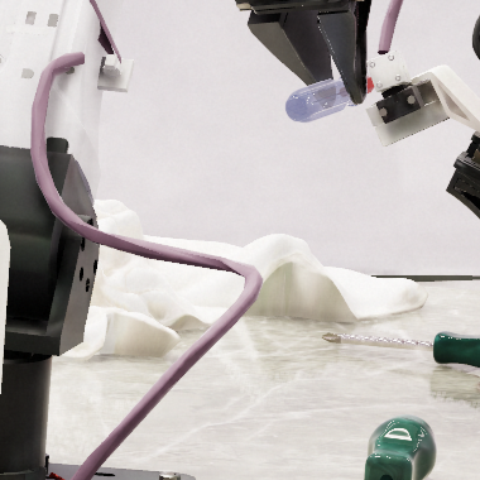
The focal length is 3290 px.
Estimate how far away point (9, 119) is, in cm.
147.5
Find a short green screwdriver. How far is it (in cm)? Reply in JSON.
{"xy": [408, 460], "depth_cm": 162.1}
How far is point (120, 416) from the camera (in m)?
1.763
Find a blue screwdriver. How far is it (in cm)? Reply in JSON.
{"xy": [324, 95], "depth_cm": 194.1}
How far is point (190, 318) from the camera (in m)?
2.008
